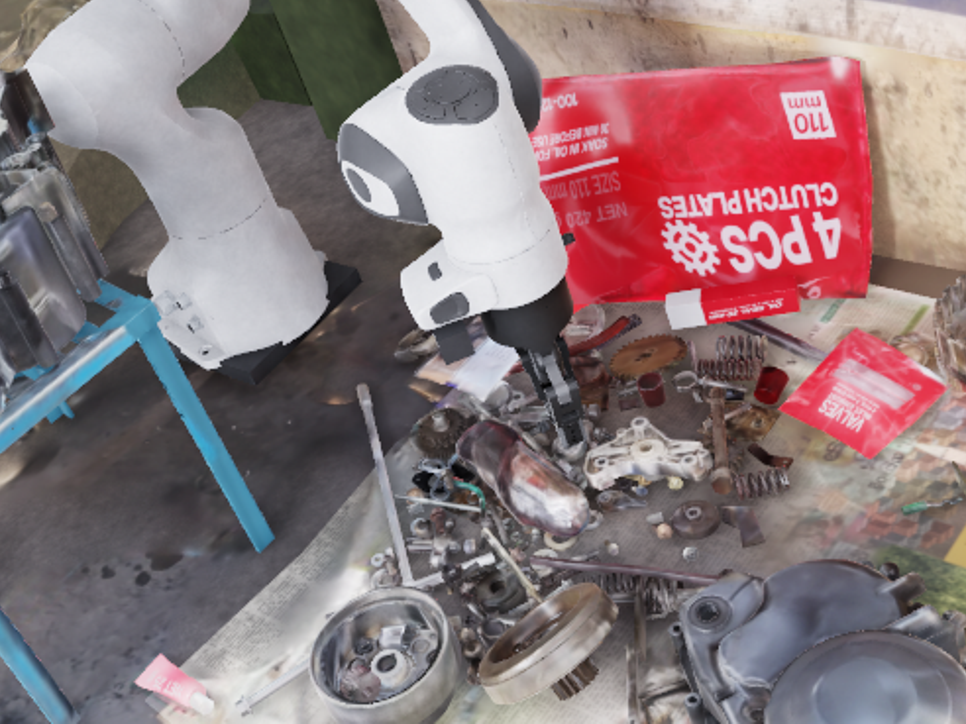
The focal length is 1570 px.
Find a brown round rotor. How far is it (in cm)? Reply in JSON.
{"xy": [560, 666], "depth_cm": 109.1}
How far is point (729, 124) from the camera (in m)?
1.338
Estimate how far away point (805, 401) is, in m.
1.299
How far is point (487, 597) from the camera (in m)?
1.244
